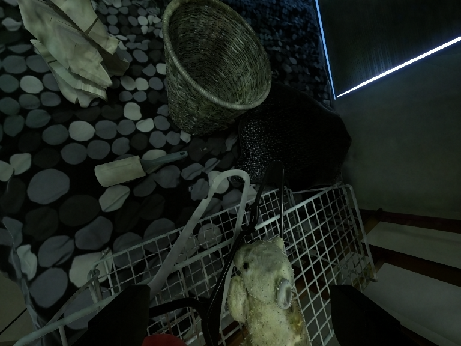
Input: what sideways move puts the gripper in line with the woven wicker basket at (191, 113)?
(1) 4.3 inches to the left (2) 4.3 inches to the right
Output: (1) 4.3 inches to the left
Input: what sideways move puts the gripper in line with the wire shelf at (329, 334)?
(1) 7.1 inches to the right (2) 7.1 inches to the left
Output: (1) 7.1 inches to the right
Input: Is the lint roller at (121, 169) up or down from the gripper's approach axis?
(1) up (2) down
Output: (1) up
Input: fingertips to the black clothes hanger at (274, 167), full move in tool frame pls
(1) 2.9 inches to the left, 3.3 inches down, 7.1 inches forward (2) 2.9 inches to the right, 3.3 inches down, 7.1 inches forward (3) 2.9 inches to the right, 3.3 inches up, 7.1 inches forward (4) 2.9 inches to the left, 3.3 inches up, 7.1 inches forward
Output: (3) 2.9 inches to the right, 3.3 inches up, 7.1 inches forward
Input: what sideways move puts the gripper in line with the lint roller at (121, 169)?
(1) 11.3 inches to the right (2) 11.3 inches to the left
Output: (2) 11.3 inches to the left
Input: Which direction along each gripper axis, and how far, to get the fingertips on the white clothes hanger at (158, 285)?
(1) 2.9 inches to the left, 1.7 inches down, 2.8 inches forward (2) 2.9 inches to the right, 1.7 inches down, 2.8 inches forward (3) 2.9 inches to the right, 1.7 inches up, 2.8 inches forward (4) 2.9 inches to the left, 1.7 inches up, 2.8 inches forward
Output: (1) 2.9 inches to the left, 1.7 inches down, 2.8 inches forward
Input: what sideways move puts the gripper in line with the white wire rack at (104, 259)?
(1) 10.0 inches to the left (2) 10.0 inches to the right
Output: (1) 10.0 inches to the left
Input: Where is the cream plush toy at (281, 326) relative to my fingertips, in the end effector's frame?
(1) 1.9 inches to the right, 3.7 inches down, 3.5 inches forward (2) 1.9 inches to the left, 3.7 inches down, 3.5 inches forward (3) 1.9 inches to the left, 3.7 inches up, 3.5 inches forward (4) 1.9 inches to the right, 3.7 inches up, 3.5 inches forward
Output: (1) 1.9 inches to the right, 3.7 inches down, 3.5 inches forward
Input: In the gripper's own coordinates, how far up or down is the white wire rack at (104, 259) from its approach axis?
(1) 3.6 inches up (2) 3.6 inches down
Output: (2) 3.6 inches down
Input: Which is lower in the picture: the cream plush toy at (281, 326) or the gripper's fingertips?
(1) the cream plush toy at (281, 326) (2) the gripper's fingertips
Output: (1) the cream plush toy at (281, 326)
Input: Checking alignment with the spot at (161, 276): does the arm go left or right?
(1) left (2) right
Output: (1) left
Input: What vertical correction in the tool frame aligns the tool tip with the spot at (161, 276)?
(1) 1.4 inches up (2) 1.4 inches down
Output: (2) 1.4 inches down
